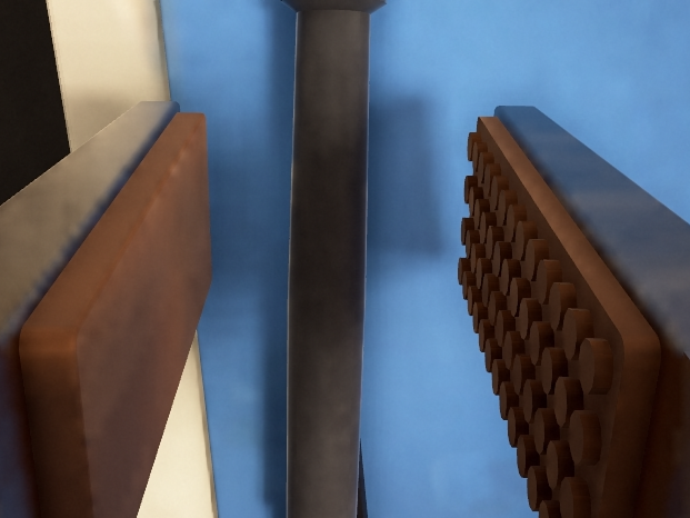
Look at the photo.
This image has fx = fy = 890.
displacement to pixel (223, 440), fingertip origin, gripper axes
Answer in centimetres. Answer in a sentence.
Answer:
To land the fingertips on pixel (223, 440), translate the gripper 1.5 cm to the left, 3.7 cm down and 0.9 cm forward.
What is the Euclidean distance from the gripper fingertips to pixel (231, 182) (centimetres)? Answer in a sentence.
Answer:
Pixel (231, 182) sits 2.1 cm from the gripper's fingertips.
